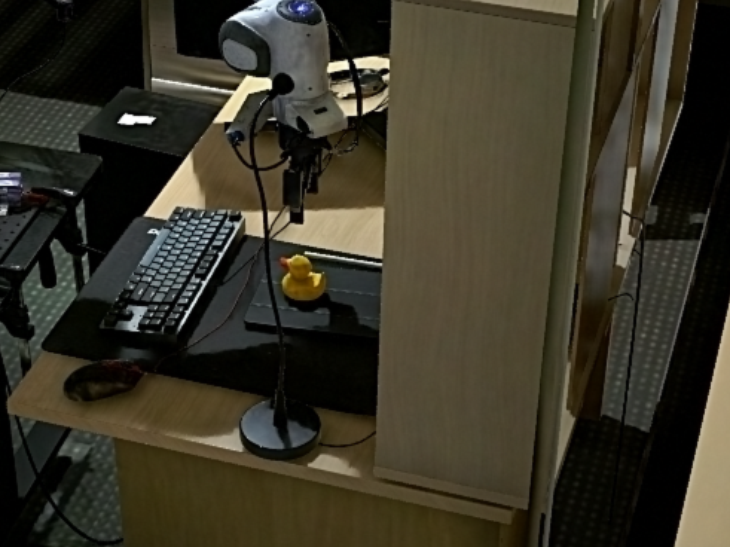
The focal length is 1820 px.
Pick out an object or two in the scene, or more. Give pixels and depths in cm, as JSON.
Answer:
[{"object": "yellow duck", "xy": [308, 289], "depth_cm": 290.5}, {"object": "black gooseneck microphone", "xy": [268, 427], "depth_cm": 265.3}]

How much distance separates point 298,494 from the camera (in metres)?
2.68

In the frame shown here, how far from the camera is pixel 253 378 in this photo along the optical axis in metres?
2.77

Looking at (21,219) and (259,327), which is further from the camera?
(21,219)

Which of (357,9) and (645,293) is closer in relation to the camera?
(357,9)

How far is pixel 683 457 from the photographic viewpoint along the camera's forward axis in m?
3.82

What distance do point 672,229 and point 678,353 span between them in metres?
0.51

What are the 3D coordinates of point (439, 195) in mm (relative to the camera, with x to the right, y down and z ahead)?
(94, -99, 2307)

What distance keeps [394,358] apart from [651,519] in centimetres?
135.7

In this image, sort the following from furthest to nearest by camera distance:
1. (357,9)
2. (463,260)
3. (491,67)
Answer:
1. (357,9)
2. (463,260)
3. (491,67)

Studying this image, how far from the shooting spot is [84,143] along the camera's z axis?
397.1 centimetres

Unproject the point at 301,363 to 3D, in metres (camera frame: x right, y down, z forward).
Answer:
(-0.099, 0.139, 2.806)

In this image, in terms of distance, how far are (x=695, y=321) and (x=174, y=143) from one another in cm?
127.2

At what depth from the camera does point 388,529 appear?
2.67 m

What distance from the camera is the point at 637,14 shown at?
2529 millimetres

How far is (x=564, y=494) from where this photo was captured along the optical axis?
371.9 cm

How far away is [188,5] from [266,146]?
0.971 ft

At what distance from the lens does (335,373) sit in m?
2.79
